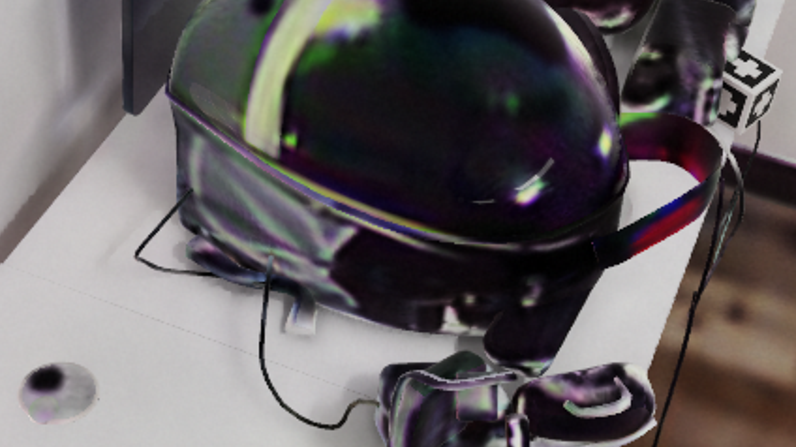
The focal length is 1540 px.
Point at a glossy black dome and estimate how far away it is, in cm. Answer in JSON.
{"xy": [376, 139], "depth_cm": 135.1}
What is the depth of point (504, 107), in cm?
137.4
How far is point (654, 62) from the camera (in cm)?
168.9
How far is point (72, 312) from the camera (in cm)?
144.1
